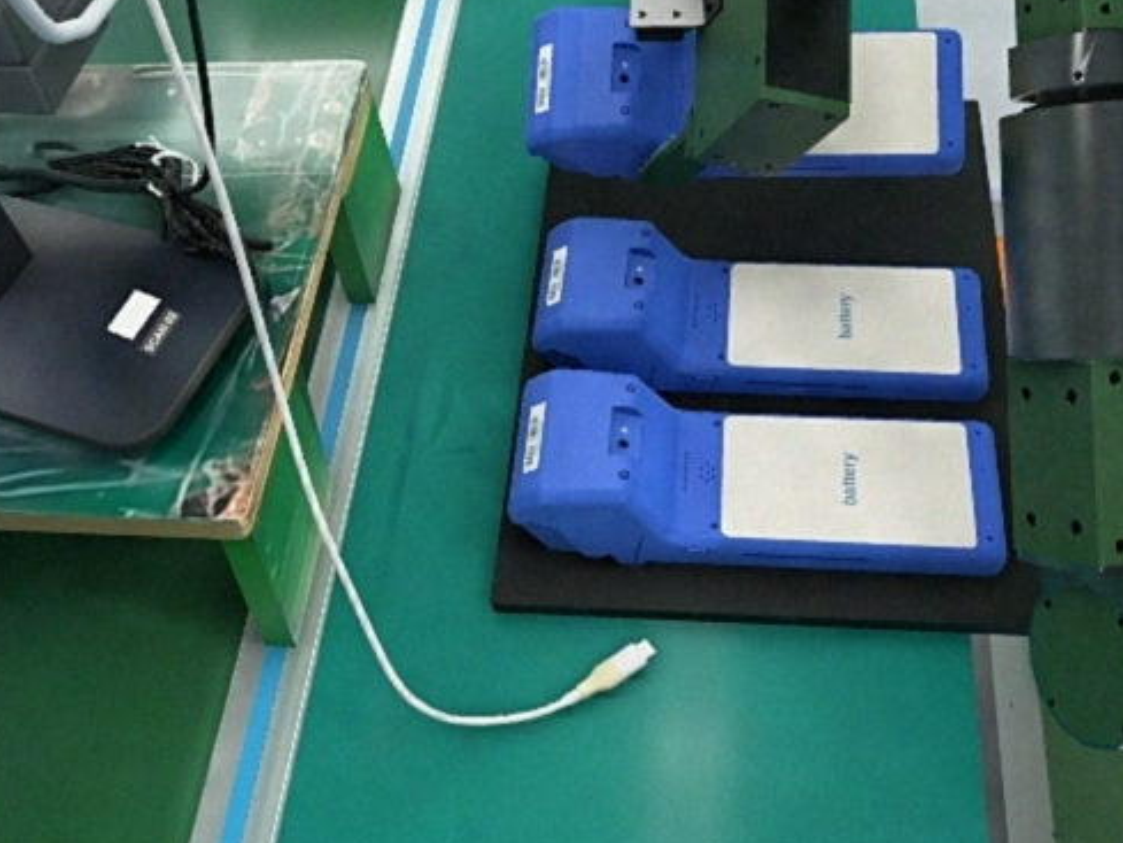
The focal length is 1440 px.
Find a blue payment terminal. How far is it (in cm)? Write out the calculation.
Position in the image: (788, 495)
Edges: (516, 454), (1003, 519)
Size in the image = sqrt((1003 - 516)^2 + (519 - 454)^2) = 491 px
Actual size: about 22.4 cm
Depth = focal length * actual size / size in the image = 1440 * 22.4 / 491 = 65.7 cm
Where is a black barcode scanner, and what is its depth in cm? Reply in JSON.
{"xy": [1, 334], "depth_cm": 66.2}
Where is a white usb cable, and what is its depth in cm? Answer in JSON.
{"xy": [616, 671], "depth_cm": 65.0}
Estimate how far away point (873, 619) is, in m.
0.649
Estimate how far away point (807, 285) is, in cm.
75.2
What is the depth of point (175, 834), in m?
0.644
